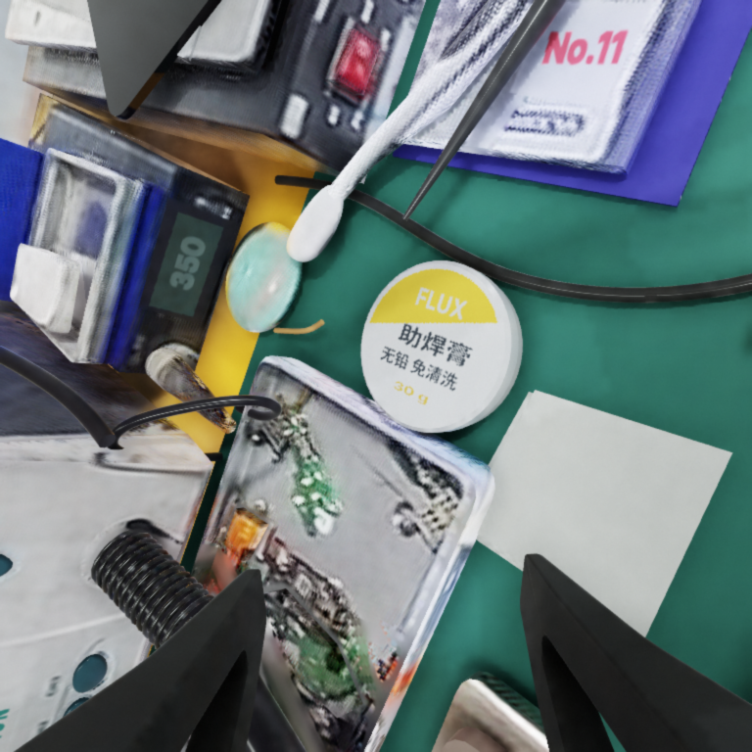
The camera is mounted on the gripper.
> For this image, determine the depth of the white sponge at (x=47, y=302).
189 mm
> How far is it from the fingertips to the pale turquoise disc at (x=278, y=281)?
120 mm
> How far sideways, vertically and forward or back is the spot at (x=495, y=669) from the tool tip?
29 mm to the right; 50 mm down; 20 mm forward
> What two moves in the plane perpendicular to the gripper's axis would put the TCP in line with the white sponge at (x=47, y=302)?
123 mm to the left; 33 mm up
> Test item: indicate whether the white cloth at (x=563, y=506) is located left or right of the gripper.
right
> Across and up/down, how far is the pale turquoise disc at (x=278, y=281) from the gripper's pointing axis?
40 mm to the left; 39 mm up
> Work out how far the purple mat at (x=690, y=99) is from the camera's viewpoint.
123 mm
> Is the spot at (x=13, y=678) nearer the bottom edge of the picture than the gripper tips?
yes
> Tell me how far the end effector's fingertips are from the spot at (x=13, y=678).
139 mm
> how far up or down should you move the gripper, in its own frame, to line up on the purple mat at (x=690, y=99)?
93 mm up
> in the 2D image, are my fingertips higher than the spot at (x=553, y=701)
yes
